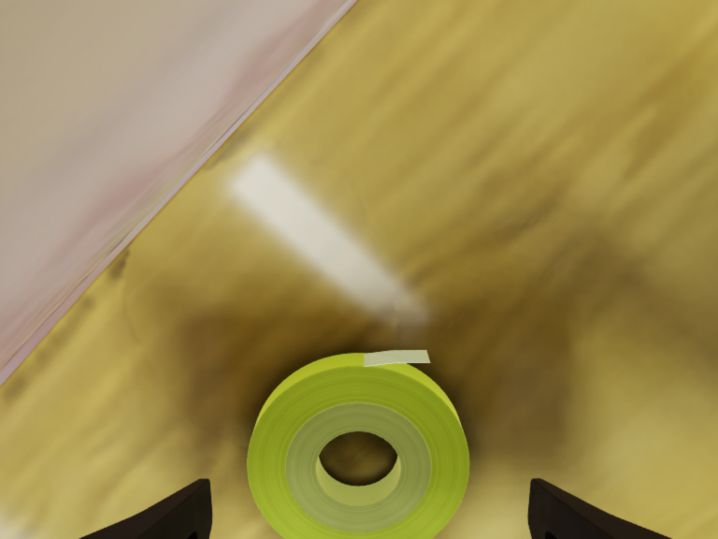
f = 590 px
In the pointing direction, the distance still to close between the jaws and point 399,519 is 0.016 m.
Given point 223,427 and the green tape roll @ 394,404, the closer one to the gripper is the green tape roll.
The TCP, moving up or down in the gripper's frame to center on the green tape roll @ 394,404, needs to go 0.020 m up.
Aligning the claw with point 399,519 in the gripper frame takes 0.010 m to the right and 0.020 m down.
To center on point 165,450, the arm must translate left.
